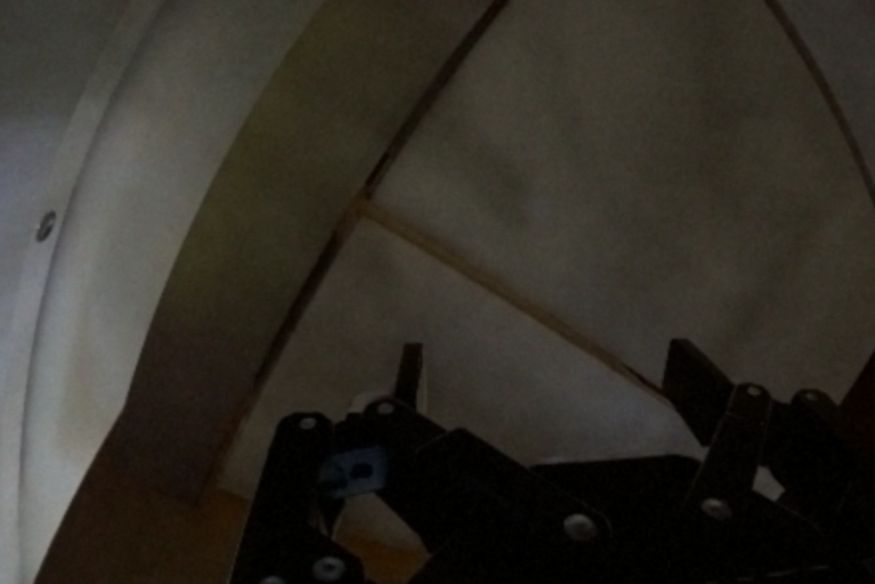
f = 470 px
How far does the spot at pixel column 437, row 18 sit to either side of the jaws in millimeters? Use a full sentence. Relative to the jaws, the side-to-side position of the spot at pixel column 437, row 18 is 39 mm to the left.
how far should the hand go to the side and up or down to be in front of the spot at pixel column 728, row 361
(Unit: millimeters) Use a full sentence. Getting the TCP in line with the spot at pixel column 728, row 361 takes 125 mm to the right and 37 mm down.
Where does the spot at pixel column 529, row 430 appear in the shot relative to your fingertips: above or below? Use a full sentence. In the shot, the spot at pixel column 529, row 430 is below the fingertips.
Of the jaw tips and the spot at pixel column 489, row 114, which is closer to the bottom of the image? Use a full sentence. The jaw tips are nearer the bottom of the image than the spot at pixel column 489, row 114.
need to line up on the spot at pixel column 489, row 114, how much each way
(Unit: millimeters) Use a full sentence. Getting the TCP in line with the spot at pixel column 489, row 114 takes 21 mm to the left and 82 mm up.
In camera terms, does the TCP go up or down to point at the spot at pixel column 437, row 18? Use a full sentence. Per the wrist feed, pointing the jaws at the spot at pixel column 437, row 18 needs a move up.
